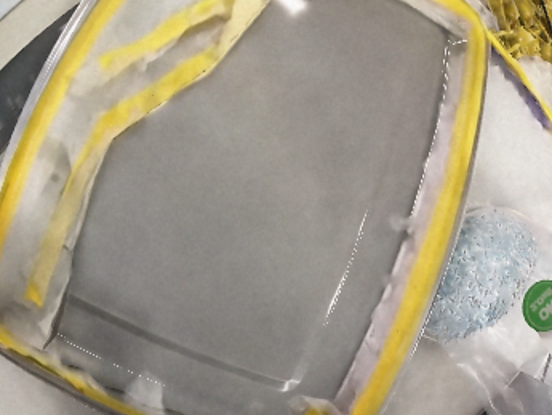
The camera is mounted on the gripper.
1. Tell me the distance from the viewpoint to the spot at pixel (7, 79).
6.4 inches
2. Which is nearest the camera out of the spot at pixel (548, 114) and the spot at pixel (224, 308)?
The spot at pixel (224, 308)
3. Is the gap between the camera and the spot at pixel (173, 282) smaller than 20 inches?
Yes
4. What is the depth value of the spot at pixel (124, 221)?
6.6 inches
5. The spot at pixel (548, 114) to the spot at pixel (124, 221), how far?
12.8 inches
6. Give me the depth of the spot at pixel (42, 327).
6.0 inches
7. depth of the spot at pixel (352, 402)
6.5 inches
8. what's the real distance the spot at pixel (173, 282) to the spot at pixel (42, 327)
3.6 inches
